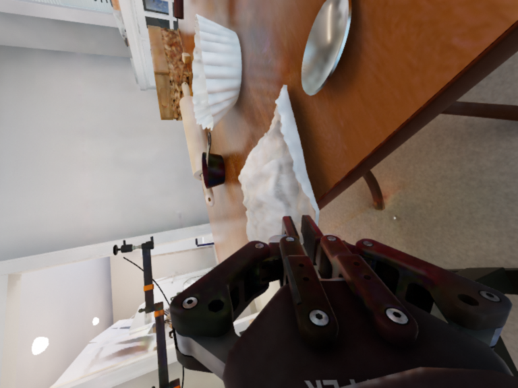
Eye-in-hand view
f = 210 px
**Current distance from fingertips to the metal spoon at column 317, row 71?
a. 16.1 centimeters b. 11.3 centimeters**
b

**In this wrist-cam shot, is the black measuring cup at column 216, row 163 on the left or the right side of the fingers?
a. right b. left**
b

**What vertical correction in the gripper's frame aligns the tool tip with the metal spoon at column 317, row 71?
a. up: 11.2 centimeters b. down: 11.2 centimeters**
a

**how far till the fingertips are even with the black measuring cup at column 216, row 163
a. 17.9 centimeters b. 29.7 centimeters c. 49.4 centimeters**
b

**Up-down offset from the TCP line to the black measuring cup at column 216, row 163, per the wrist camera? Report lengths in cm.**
Up: 0.5 centimeters.

